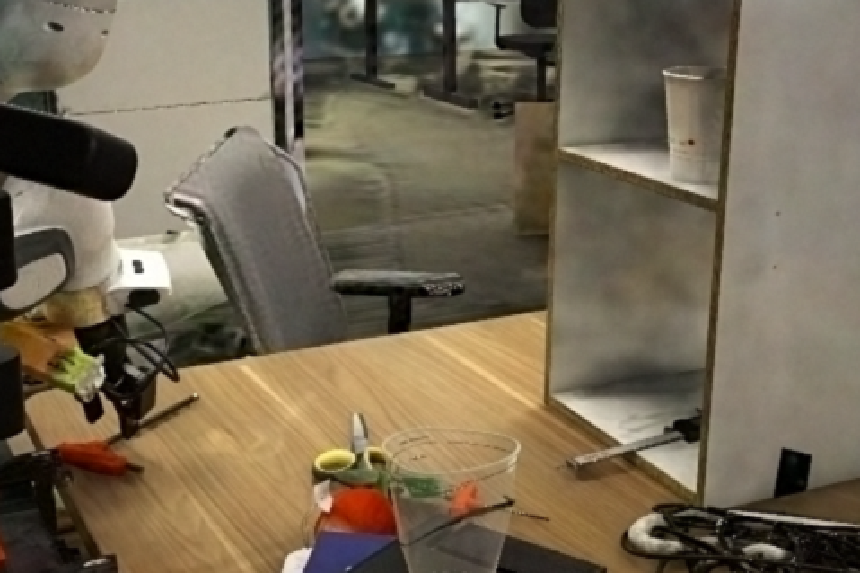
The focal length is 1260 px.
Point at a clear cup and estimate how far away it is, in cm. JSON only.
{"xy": [433, 521], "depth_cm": 86.6}
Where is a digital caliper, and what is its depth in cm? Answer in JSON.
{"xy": [679, 430], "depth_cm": 138.0}
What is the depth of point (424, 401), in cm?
152.6
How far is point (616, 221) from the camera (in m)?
1.480
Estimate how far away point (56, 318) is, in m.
1.246
